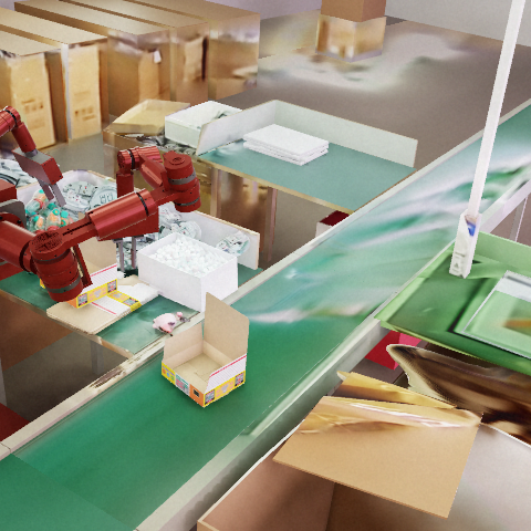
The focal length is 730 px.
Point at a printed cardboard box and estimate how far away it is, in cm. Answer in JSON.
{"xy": [225, 334], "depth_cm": 193.2}
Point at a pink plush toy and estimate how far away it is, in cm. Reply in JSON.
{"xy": [159, 322], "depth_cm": 206.2}
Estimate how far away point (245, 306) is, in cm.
225.9
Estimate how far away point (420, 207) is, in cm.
307.2
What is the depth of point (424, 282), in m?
2.497
